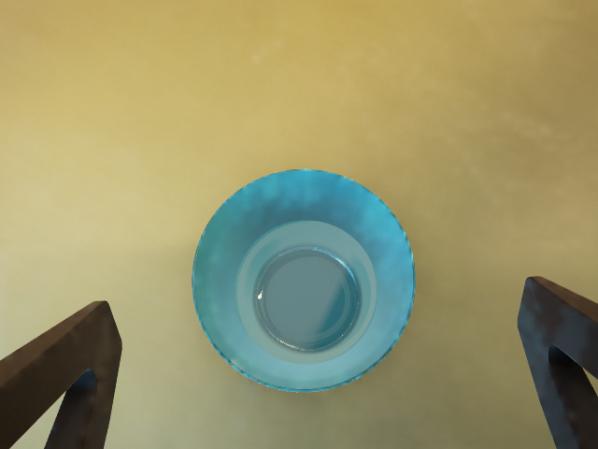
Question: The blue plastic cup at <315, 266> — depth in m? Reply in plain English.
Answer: The range from the camera to the blue plastic cup at <315, 266> is 0.221 metres.

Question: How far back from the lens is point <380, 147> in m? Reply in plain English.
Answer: The camera sees point <380, 147> at a depth of 0.273 metres.

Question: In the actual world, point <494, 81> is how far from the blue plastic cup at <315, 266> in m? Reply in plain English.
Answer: From point <494, 81> to the blue plastic cup at <315, 266> it is 0.149 metres.

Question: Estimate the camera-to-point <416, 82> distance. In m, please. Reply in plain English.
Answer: Point <416, 82> sits 0.282 metres from the camera.

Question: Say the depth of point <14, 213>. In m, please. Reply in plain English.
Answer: From the lens, point <14, 213> is about 0.272 metres away.

